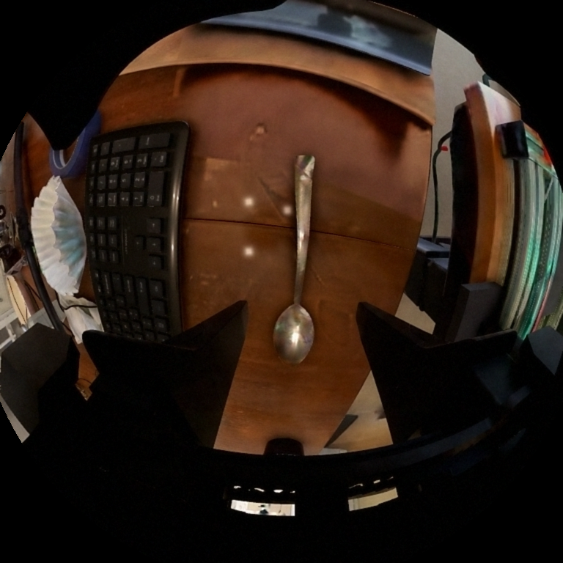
[INFO] distance camera to pixel x=222, y=381: 0.074 meters
[INFO] nearer to lens (pixel x=469, y=134 / pixel x=473, y=367): Pixel x=473, y=367
[INFO] pixel x=410, y=150 compared to the black keyboard located at x=146, y=303, nearer: Pixel x=410, y=150
[INFO] depth of the silver spoon located at x=288, y=329: 0.221 meters
[INFO] farther one between pixel x=464, y=178 and pixel x=445, y=226: Pixel x=445, y=226
[INFO] range the silver spoon located at x=288, y=329 to the black keyboard located at x=146, y=303: 0.163 meters
[INFO] camera range to pixel x=113, y=226: 0.170 meters
